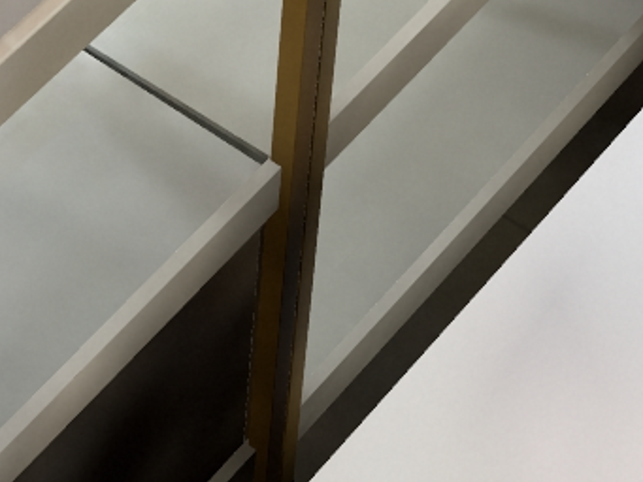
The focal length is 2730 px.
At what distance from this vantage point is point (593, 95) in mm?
3122

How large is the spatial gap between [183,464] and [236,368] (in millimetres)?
111

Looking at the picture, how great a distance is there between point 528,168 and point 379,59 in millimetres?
601

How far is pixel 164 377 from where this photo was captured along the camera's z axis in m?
2.51

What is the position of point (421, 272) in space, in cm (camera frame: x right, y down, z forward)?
(10.7, 3.3, 293.4)

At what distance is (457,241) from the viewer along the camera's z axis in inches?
117.30

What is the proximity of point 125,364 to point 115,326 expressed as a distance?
0.196ft

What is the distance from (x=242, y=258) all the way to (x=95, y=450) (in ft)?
0.73

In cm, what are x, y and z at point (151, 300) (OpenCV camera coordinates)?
(-14.5, 5.1, 232.8)

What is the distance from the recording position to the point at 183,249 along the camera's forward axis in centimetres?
236.0

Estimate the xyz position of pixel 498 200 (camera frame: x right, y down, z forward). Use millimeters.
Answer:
(195, -45, 3029)

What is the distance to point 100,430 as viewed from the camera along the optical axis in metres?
2.44

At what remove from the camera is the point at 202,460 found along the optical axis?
2.73 metres

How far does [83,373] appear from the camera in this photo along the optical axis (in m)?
2.29

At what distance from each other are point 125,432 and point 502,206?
2.314ft

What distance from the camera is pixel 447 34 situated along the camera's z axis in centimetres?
258.8

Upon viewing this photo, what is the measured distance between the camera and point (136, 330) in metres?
2.34
